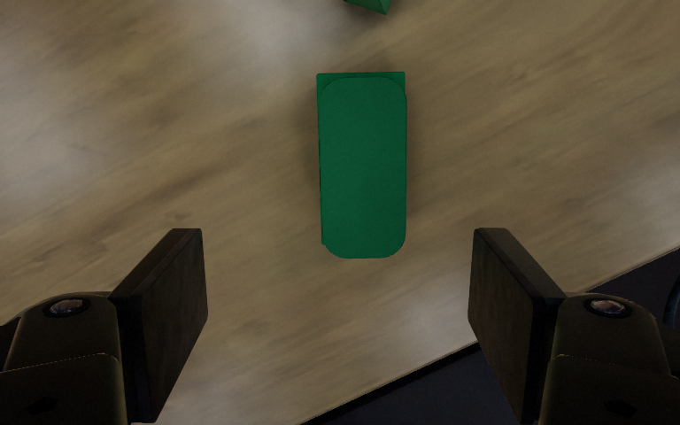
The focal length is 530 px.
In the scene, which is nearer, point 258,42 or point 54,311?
point 54,311

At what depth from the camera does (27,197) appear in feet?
0.774

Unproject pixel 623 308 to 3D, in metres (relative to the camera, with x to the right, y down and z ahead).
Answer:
(0.037, 0.013, 0.069)

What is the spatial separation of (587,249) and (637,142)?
5.1 cm

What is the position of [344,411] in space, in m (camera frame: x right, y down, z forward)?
(0.003, 0.122, 0.323)

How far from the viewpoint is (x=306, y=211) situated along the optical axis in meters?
0.236

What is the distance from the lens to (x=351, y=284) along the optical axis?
0.244 m

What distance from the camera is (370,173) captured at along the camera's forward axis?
0.172 metres

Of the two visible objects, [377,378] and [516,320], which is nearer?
[516,320]

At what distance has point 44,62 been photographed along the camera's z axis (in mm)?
222

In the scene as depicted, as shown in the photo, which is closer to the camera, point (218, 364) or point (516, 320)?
point (516, 320)

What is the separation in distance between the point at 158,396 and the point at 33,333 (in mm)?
29

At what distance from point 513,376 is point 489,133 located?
0.157 m

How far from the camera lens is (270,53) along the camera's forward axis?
220 millimetres

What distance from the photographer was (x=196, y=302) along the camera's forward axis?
110 mm

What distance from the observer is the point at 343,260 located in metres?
0.241

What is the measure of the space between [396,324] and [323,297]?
37 mm

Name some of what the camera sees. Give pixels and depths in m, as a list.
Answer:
- green block (378, 115): 0.167 m
